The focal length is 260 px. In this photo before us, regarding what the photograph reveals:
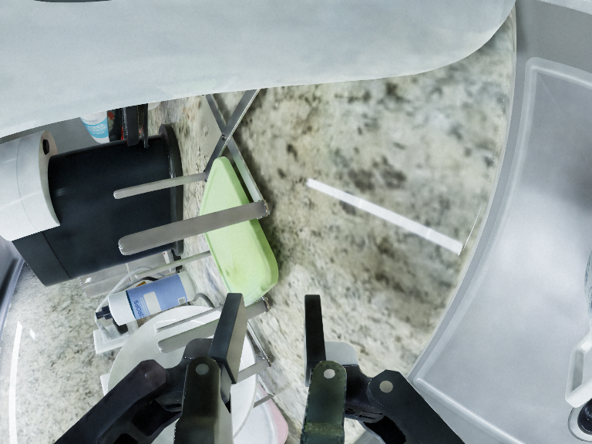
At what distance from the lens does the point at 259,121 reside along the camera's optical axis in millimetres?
158

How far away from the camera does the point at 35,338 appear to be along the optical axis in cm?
34.1

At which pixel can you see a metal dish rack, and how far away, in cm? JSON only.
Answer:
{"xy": [136, 245], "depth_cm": 11.7}

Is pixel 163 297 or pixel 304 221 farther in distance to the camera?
pixel 163 297

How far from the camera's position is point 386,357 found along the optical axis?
119 mm

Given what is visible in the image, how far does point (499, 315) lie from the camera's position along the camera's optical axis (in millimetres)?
188

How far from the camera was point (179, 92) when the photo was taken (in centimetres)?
2.6

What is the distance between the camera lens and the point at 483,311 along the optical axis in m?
0.202

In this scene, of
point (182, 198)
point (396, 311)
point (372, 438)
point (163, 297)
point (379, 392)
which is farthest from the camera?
point (163, 297)

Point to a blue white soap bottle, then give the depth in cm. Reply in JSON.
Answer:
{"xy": [138, 301], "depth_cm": 39.8}

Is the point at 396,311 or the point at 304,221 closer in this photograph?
the point at 396,311

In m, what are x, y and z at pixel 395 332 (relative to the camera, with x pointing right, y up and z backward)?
(0.048, -0.054, -0.111)

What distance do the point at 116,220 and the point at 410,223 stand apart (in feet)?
1.279

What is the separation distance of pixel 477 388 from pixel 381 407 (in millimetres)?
284

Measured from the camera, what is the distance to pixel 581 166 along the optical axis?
10.8cm

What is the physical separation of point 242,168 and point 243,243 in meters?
0.056

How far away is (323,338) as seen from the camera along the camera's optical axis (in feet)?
0.296

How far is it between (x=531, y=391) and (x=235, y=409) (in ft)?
1.106

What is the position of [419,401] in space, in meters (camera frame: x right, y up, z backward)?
(0.038, -0.056, -0.060)
